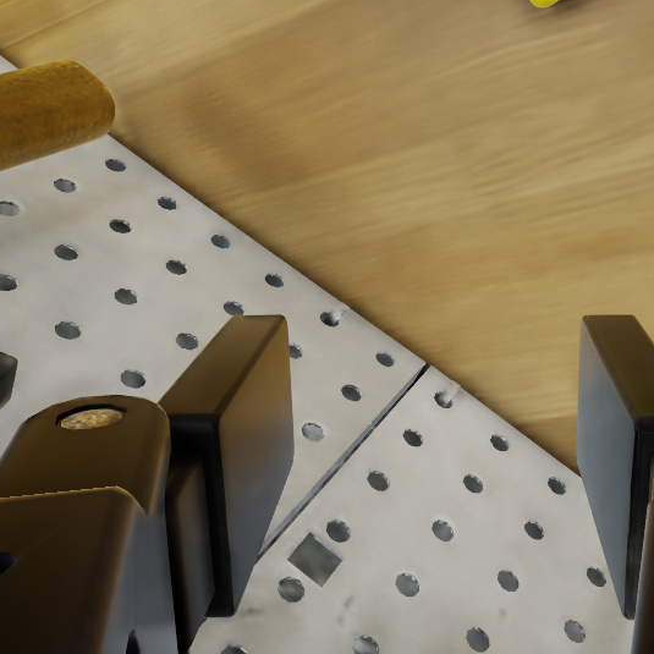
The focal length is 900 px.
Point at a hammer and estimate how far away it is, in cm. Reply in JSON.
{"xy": [23, 128], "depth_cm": 26.0}
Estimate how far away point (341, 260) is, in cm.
33.6
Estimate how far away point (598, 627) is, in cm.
28.1
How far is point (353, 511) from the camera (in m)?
0.269
